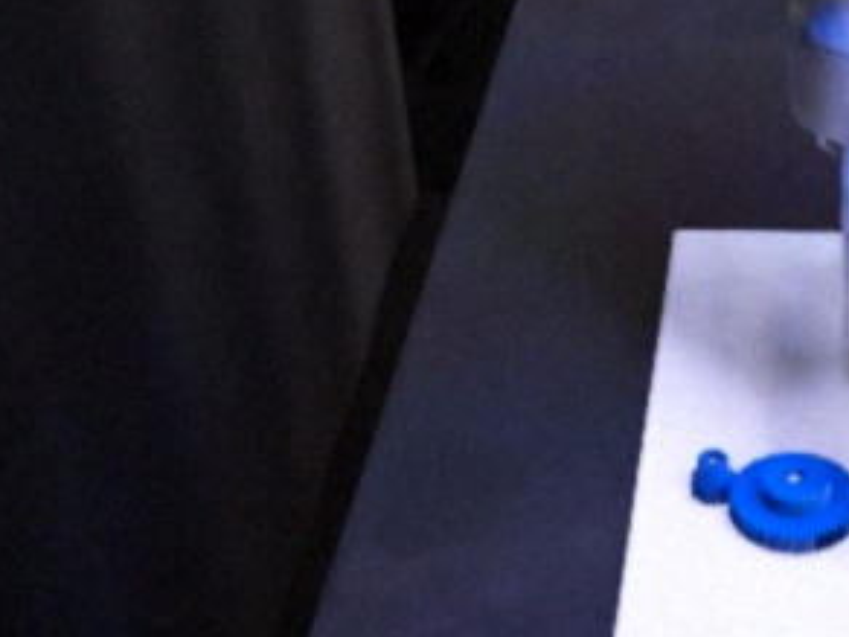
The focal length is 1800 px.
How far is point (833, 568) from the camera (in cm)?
81.9
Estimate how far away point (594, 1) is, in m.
1.366
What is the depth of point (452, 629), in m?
0.807
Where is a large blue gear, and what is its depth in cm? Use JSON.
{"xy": [786, 507], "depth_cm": 83.3}
